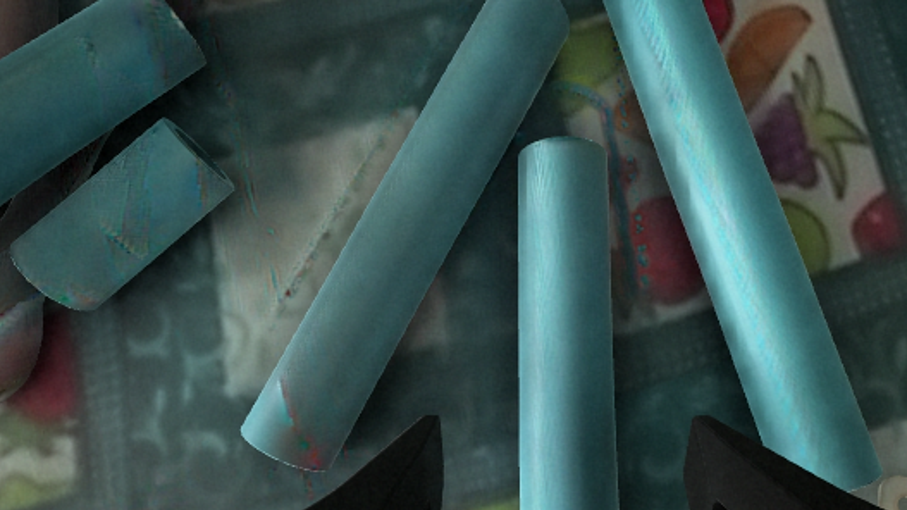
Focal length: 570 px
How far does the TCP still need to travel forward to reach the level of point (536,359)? 2.3 cm
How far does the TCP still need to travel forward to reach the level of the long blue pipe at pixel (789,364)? 2.1 cm
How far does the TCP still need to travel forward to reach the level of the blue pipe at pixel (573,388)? 1.8 cm
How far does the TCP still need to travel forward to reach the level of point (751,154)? 4.7 cm
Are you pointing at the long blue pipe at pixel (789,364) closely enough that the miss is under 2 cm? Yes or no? no
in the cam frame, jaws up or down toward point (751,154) up
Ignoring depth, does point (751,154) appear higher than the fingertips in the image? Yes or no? yes
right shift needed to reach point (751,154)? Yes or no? yes
